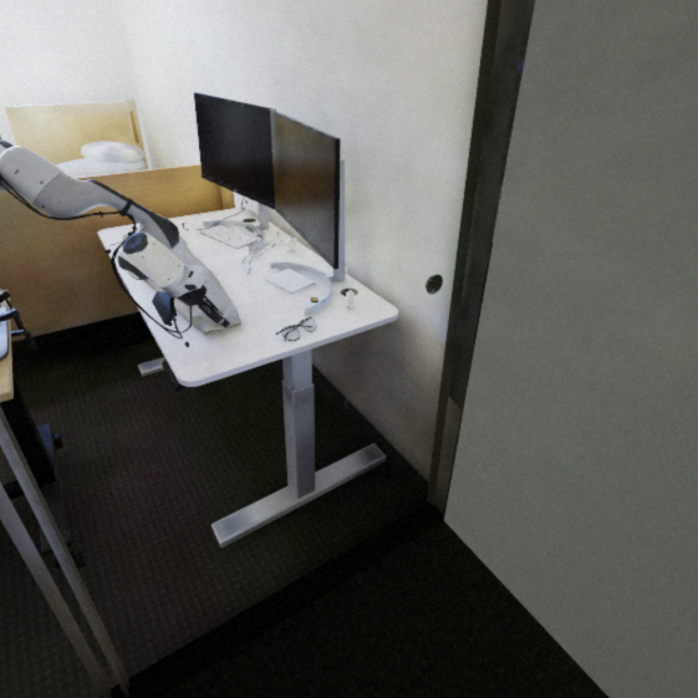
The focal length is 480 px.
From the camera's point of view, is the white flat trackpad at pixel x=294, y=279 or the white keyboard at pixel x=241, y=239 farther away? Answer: The white keyboard.
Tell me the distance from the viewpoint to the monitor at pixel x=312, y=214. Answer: 1.48 meters.
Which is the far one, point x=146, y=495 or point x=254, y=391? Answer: Point x=254, y=391.
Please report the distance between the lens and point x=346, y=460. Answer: 2.02 meters.
